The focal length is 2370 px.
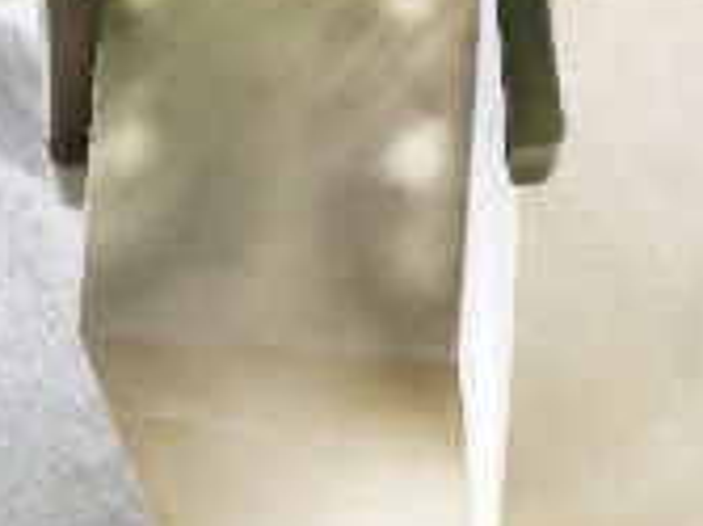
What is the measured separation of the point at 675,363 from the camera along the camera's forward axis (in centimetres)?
116.2

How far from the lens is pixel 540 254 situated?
1193 millimetres

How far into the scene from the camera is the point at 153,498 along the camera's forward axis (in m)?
0.268

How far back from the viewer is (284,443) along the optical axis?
256mm

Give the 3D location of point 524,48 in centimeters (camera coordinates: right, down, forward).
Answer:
(2.1, -2.6, 29.0)

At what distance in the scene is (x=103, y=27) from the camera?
0.290 m

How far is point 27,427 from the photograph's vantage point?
3.005 feet

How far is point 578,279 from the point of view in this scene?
118.5 cm

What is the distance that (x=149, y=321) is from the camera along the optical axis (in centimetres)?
25.4

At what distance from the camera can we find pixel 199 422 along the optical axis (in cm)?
25.8
